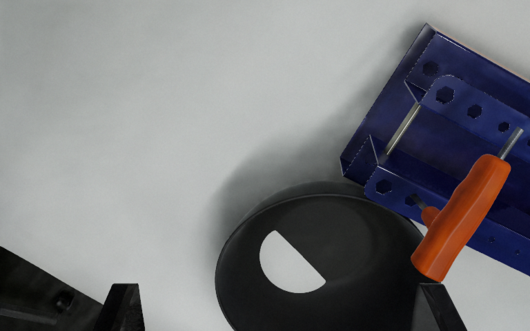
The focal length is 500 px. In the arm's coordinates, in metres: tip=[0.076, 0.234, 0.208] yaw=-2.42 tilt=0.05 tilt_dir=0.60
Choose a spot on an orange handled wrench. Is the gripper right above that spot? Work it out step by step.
Orange handled wrench: pixel (491, 180)
Where the gripper would land: (287, 77)
Error right in the picture ~ 0.106 m
Error up in the picture ~ -0.011 m
Picture right, in the arm's axes = (cos(yaw), sin(yaw)) = (cos(-2.42), sin(-2.42)) = (-0.751, -0.661)
Picture up, in the arm's axes = (-sin(yaw), cos(yaw)) = (0.661, -0.751)
Move = error right * picture right + error up * picture up = 0.106 * (-0.751, -0.661) + (-0.011) * (0.661, -0.751) = (-0.087, -0.062) m
Target = tip + move = (0.076, 0.234) + (-0.087, -0.062) = (-0.011, 0.172) m
Distance to move = sqrt((-0.087)**2 + (-0.062)**2) = 0.107 m
Lined up (within 0.02 m)? 0.107 >= 0.02, so no
